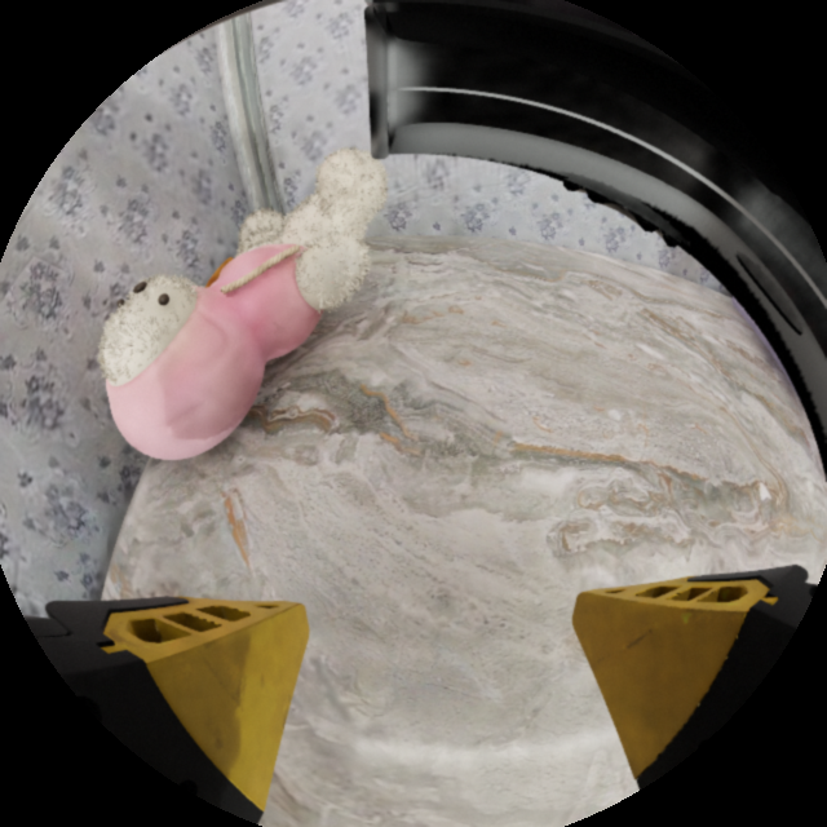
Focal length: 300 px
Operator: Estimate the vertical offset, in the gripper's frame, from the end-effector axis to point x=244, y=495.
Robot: 15 millimeters up.
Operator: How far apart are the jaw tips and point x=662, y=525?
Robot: 155 millimeters.
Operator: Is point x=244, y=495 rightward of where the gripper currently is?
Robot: No.
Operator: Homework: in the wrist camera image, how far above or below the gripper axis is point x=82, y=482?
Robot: 6 millimeters up.
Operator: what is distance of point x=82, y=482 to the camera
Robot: 141 millimeters.
